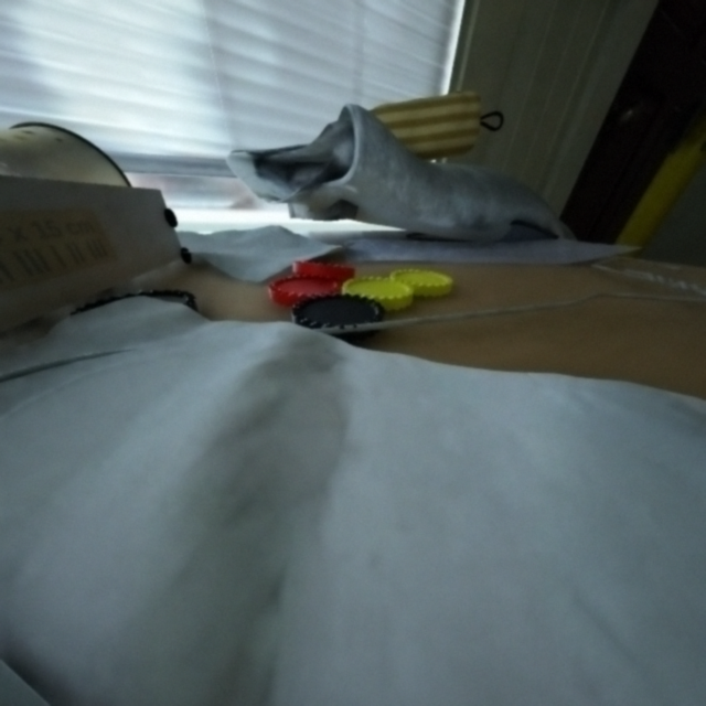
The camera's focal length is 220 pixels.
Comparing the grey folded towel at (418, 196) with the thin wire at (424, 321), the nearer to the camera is the thin wire.
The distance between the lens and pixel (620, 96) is 25.2 inches.
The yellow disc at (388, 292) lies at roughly 3.9 inches from the camera.
